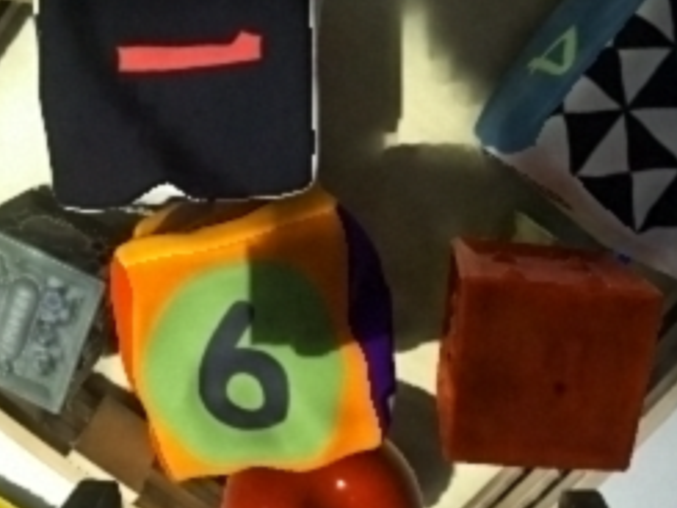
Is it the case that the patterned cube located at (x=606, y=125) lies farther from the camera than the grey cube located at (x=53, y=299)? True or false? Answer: false
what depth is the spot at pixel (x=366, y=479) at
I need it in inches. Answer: around 9.2 inches
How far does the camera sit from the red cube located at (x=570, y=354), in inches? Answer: around 6.9 inches
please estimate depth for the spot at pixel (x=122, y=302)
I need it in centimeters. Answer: around 20.3 centimeters
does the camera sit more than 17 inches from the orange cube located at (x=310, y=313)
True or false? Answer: false
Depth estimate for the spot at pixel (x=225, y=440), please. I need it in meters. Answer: around 0.207 meters
